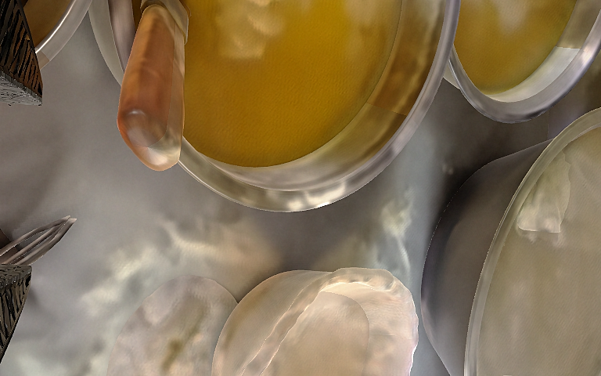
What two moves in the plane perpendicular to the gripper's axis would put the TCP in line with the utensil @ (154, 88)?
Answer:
0.019 metres right, 0.037 metres up
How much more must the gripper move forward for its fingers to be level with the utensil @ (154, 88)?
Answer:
roughly 0.061 metres
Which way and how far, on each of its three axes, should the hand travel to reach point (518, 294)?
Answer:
0.219 metres right, 0.077 metres down, 0.381 metres forward
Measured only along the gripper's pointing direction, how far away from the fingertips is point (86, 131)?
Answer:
roughly 0.202 metres
